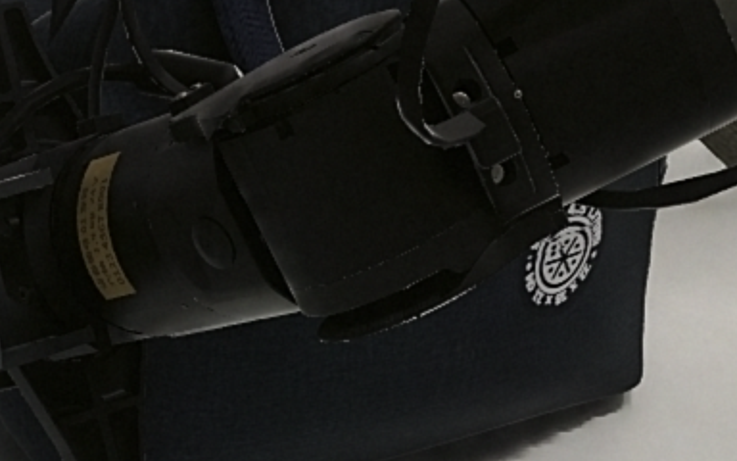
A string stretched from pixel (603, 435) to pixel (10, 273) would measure 29 centimetres.
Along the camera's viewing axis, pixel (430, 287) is 57 centimetres out.
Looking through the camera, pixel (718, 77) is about 55 centimetres away.
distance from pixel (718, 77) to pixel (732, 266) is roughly 42 centimetres
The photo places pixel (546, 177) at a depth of 55 centimetres.
